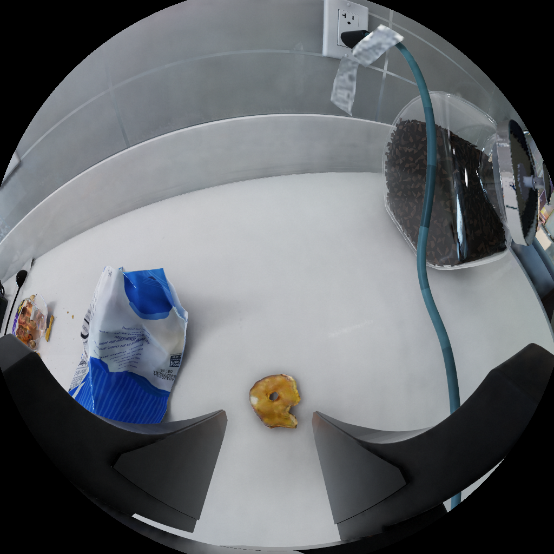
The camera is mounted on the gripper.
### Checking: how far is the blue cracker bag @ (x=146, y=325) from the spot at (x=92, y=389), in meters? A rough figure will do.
approx. 0.07 m

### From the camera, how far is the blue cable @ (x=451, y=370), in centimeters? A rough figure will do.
approx. 9 cm

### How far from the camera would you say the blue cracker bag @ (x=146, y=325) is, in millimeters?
approx. 127 mm

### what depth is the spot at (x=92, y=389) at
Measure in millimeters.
approx. 84 mm

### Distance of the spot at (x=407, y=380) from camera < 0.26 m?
yes

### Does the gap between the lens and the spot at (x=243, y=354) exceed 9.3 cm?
yes

